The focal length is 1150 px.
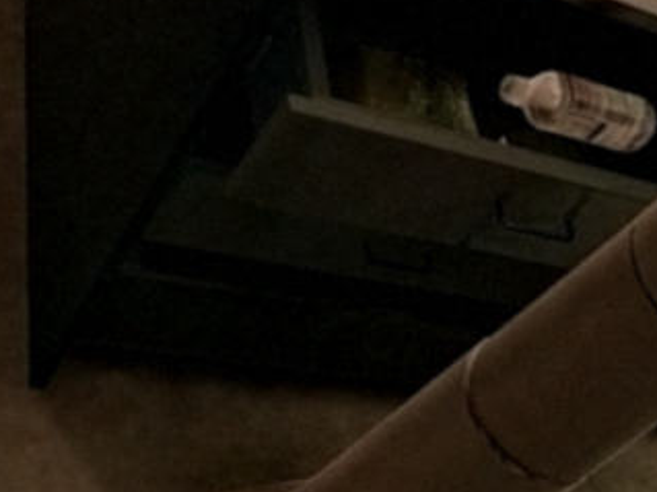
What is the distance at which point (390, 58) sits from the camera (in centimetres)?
123.2

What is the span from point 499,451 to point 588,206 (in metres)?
0.31

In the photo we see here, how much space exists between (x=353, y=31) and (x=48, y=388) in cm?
64.2

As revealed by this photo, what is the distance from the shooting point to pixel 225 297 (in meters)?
1.46

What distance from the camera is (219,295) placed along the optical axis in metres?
1.46

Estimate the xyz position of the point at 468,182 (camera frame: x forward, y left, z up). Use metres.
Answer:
(1.113, -0.135, 0.060)

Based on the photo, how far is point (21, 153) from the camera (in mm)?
1747

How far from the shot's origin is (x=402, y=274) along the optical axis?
1.45 m

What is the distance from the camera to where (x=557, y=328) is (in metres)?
0.91

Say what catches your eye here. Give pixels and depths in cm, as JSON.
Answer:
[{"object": "plastic bottle", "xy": [559, 108], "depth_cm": 130.8}]

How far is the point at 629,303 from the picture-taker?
851mm

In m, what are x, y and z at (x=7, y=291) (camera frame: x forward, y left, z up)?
(1.605, 0.439, -0.064)

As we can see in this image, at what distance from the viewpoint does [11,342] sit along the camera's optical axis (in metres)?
1.56
